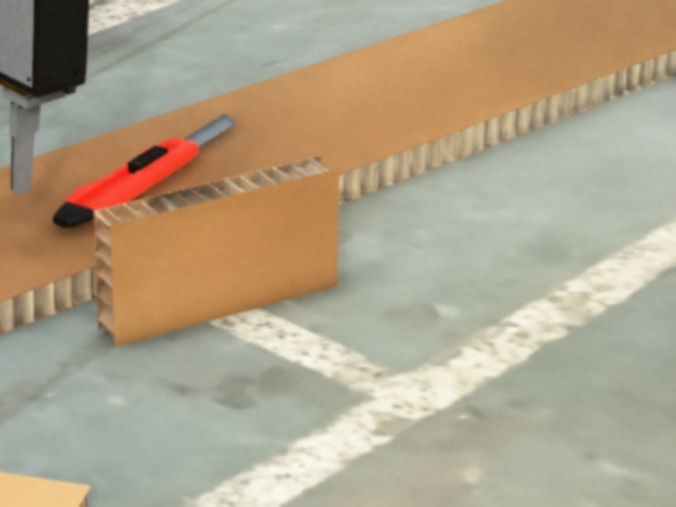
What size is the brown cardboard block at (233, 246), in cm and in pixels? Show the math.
Physical size ≈ 18.4 cm
Endpoints: (95, 280), (337, 221)
Apparent size = sqrt((337 - 95)^2 + (280 - 221)^2) = 249 px
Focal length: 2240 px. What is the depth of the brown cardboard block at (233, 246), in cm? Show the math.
Distance = focal length * physical size / apparent size = 2240 * 18.4 / 249 = 165.5 cm
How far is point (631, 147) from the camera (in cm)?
183.6
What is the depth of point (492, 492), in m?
1.386
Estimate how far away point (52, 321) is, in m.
1.582
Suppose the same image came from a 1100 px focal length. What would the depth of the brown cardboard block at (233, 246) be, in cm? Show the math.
Distance = focal length * physical size / apparent size = 1100 * 18.4 / 249 = 81.3 cm
